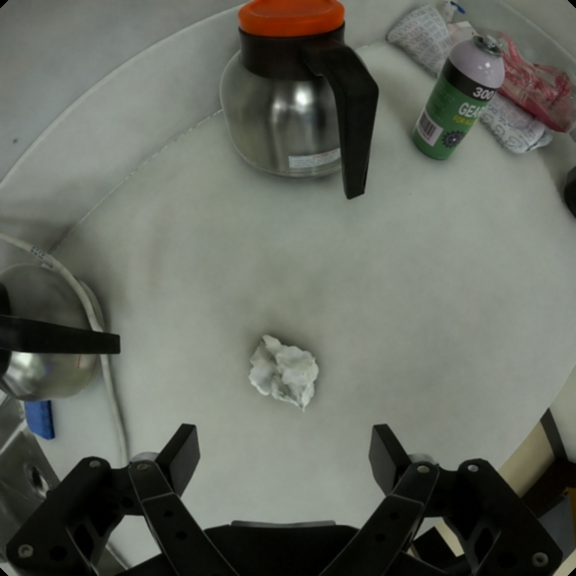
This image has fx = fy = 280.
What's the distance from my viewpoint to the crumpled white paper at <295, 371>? 0.212 meters.
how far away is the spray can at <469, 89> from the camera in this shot 0.179 meters.
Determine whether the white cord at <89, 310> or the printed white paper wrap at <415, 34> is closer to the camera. The white cord.
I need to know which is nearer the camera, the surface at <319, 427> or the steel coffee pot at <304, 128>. The steel coffee pot at <304, 128>.
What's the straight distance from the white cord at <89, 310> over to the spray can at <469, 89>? 0.454 meters.
